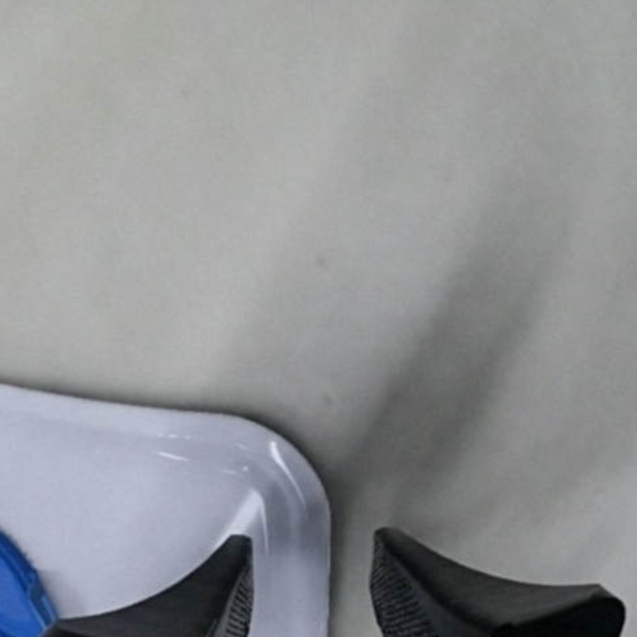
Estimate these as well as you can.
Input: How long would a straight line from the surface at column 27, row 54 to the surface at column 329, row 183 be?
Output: 176 mm
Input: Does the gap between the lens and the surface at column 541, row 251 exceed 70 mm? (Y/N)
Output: Y
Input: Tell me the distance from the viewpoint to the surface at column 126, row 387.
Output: 132 mm
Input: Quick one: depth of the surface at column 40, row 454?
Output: 135 mm
